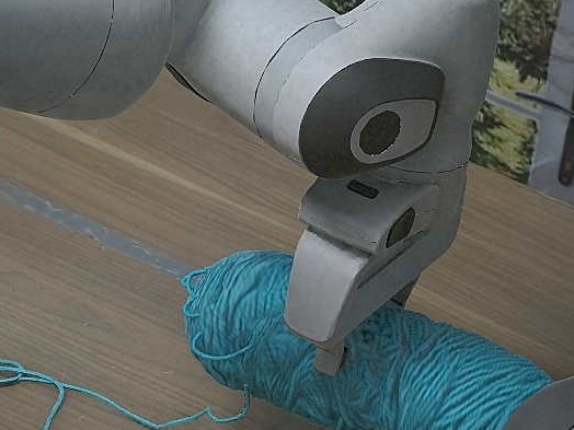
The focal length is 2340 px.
**Question:** Report the point-to-point distance between the surface at (116, 361) and the surface at (461, 112). (Unit: feet) Number only.
**Answer:** 1.4

**Question:** Does the surface at (262, 143) sit beyond the 10 feet mark from the camera? Answer yes or no.
**Answer:** no

**Question:** Give me the direct distance from the surface at (181, 373) to the surface at (140, 188). (Unit: feet) Number only.
**Answer:** 0.7

**Question:** How far is it from the surface at (262, 143) over to the surface at (15, 293) in feet? Number only.
**Answer:** 0.9

**Question:** How far back from the lens is the surface at (170, 308) in feet? Number only.
**Answer:** 6.2

**Question:** Which is the more distant of the surface at (461, 112) and the surface at (181, 373)?
**Answer:** surface at (181, 373)

